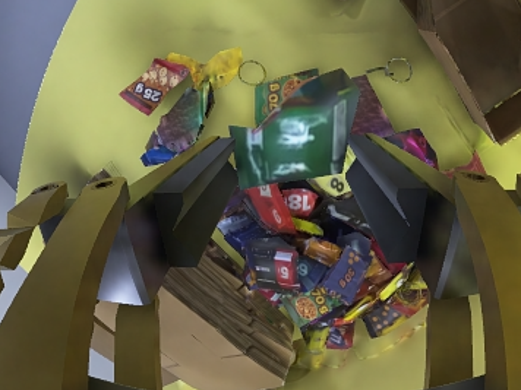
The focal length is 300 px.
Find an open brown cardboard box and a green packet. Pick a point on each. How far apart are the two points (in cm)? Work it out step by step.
Open brown cardboard box: at (485, 32), depth ≈ 20.3 cm
Green packet: at (319, 133), depth ≈ 12.0 cm
Gap in the image plane ≈ 20.0 cm
Depth gap = 20.3 − 12.0 = 8.3 cm
Distance = √(gap in the image plane² + depth gap²) = √(20.0² + 8.3²) = 21.7 cm
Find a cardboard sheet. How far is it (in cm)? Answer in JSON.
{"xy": [207, 357], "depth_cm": 36.1}
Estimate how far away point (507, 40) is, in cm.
20.1
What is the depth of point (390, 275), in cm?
29.3
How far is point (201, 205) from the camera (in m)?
0.09
